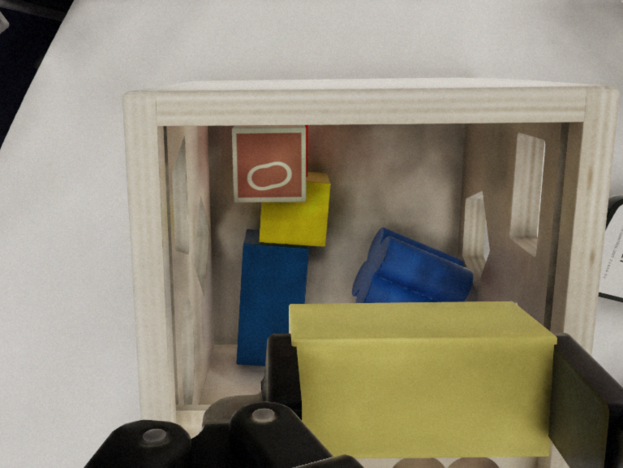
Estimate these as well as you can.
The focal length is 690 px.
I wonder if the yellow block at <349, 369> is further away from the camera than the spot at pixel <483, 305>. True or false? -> False
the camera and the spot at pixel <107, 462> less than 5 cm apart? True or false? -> False
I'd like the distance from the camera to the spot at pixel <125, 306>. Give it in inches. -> Its depth is about 13.9 in.
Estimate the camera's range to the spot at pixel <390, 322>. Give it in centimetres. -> Somewhere near 16.7 cm.
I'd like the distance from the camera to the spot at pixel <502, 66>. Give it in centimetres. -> I'd say 33.3 cm.
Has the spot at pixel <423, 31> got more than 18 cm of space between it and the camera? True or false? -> True
